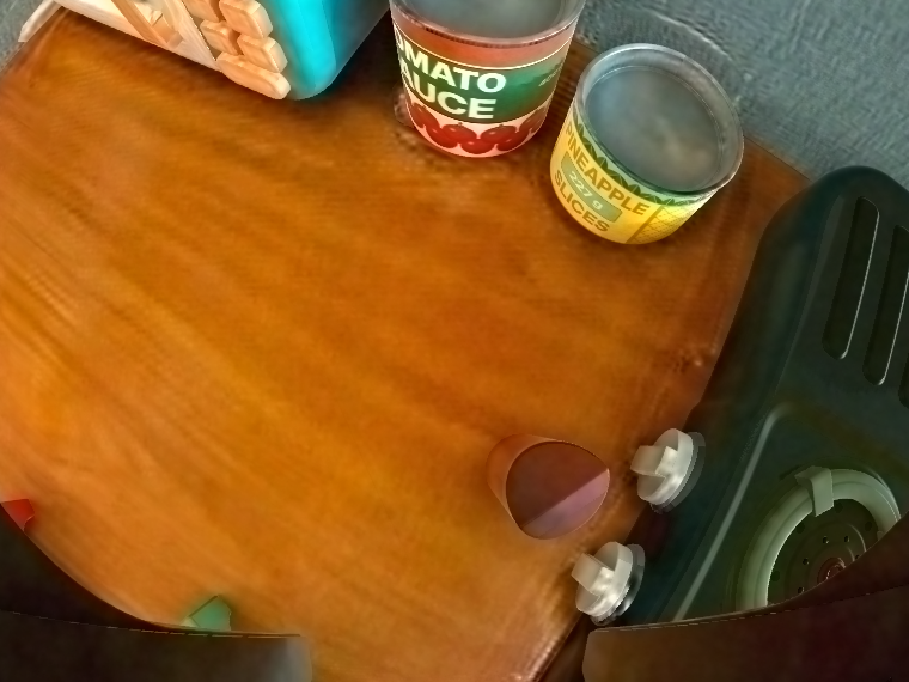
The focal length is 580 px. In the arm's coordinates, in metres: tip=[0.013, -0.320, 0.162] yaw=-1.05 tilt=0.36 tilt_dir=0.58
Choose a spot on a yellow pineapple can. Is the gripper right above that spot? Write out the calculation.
Yellow pineapple can: at (639, 116)
Going straight down, the gripper lands at: (443, 541)
Offset right in the image: about 0.071 m
Offset up in the image: about 0.154 m
Image right, in the arm's axes = (cos(yaw), sin(yaw)) = (cos(-1.05), sin(-1.05)) = (0.498, -0.867)
Image up, in the arm's axes = (-sin(yaw), cos(yaw)) = (0.867, 0.498)
Move = offset right * image right + offset up * image up = 0.071 * (0.498, -0.867) + 0.154 * (0.867, 0.498) = (0.169, 0.015) m
Goal = tip + move = (0.013, -0.320) + (0.169, 0.015) = (0.182, -0.305) m
Distance to move = sqrt(0.169^2 + 0.015^2) = 0.170 m
Lined up (within 0.02 m)? 0.170 >= 0.02, so no
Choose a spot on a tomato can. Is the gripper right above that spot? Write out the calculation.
Tomato can: at (468, 7)
Going straight down, the gripper lands at: (443, 541)
Offset right in the image: about 0.008 m
Offset up in the image: about 0.181 m
Image right, in the arm's axes = (cos(yaw), sin(yaw)) = (cos(-1.05), sin(-1.05)) = (0.498, -0.867)
Image up, in the arm's axes = (-sin(yaw), cos(yaw)) = (0.867, 0.498)
Move = offset right * image right + offset up * image up = 0.008 * (0.498, -0.867) + 0.181 * (0.867, 0.498) = (0.161, 0.083) m
Goal = tip + move = (0.013, -0.320) + (0.161, 0.083) = (0.174, -0.237) m
Distance to move = sqrt(0.161^2 + 0.083^2) = 0.181 m
Lined up (within 0.02 m)? 0.181 >= 0.02, so no
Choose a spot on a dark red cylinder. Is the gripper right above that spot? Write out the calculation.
Dark red cylinder: at (568, 491)
Going straight down, the gripper lands at: (443, 541)
Offset right in the image: about 0.031 m
Offset up in the image: about 0.030 m
Image right, in the arm's axes = (cos(yaw), sin(yaw)) = (cos(-1.05), sin(-1.05)) = (0.498, -0.867)
Image up, in the arm's axes = (-sin(yaw), cos(yaw)) = (0.867, 0.498)
Move = offset right * image right + offset up * image up = 0.031 * (0.498, -0.867) + 0.030 * (0.867, 0.498) = (0.041, -0.012) m
Goal = tip + move = (0.013, -0.320) + (0.041, -0.012) = (0.054, -0.332) m
Distance to move = sqrt(0.041^2 + (-0.012)^2) = 0.043 m
Lined up (within 0.02 m)? 0.043 >= 0.02, so no
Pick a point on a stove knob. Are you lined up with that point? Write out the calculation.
Stove knob: at (603, 576)
Going straight down, the gripper lands at: (443, 541)
Offset right in the image: about 0.055 m
Offset up in the image: about -0.009 m
Image right, in the arm's axes = (cos(yaw), sin(yaw)) = (cos(-1.05), sin(-1.05)) = (0.498, -0.867)
Image up, in the arm's axes = (-sin(yaw), cos(yaw)) = (0.867, 0.498)
Move = offset right * image right + offset up * image up = 0.055 * (0.498, -0.867) + (-0.009) * (0.867, 0.498) = (0.020, -0.052) m
Goal = tip + move = (0.013, -0.320) + (0.020, -0.052) = (0.033, -0.372) m
Distance to move = sqrt(0.020^2 + (-0.052)^2) = 0.056 m
Lined up (within 0.02 m)? 0.056 >= 0.02, so no
